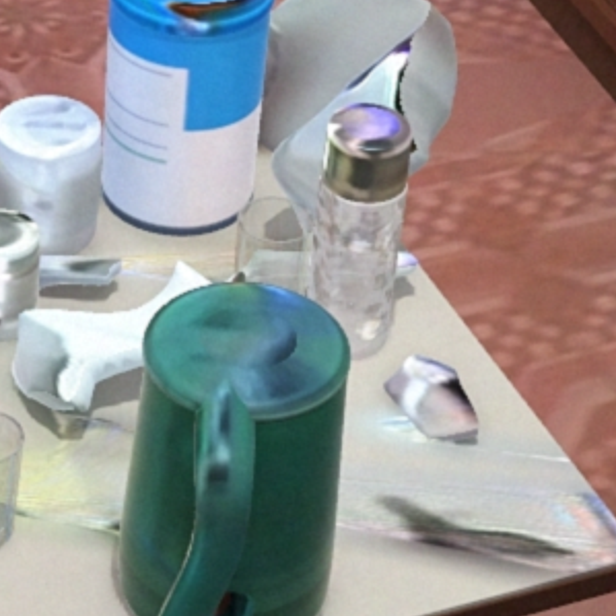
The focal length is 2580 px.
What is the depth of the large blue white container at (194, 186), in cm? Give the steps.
Actual size ≈ 12.5 cm
Edge pixels: (105, 115), (259, 127)
Apparent size = √((259 − 105)² + (127 − 115)²) = 154 px
Distance = focal length × actual size / apparent size = 2580 × 12.5 / 154 = 209.4 cm
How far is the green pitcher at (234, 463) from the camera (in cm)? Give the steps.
Actual size ≈ 13.9 cm
Edge pixels: (129, 453), (339, 473)
Apparent size = √((339 − 129)² + (473 − 453)²) = 211 px
Distance = focal length × actual size / apparent size = 2580 × 13.9 / 211 = 170.0 cm
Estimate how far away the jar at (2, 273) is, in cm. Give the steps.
Actual size ≈ 10.1 cm
Edge pixels: (2, 210), (2, 341)
Apparent size = 341 − 210 = 131 px
Distance = focal length × actual size / apparent size = 2580 × 10.1 / 131 = 198.9 cm
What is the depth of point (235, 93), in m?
2.057
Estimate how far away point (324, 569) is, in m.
1.752
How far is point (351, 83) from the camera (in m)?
2.073
